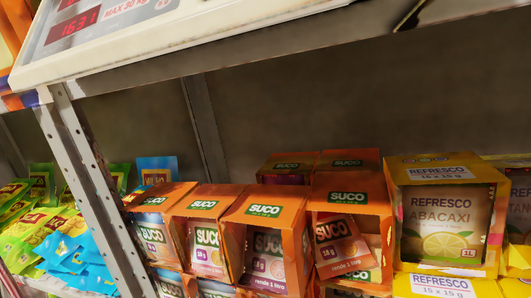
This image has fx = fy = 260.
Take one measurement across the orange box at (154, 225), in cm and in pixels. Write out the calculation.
True size ≈ 13.4 cm
Edge pixels: (148, 263), (162, 182)
Size in the image = √((162 - 148)² + (263 - 182)²) = 82 px
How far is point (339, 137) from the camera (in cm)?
52.0
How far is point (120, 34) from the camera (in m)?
0.18
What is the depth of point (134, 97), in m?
0.69
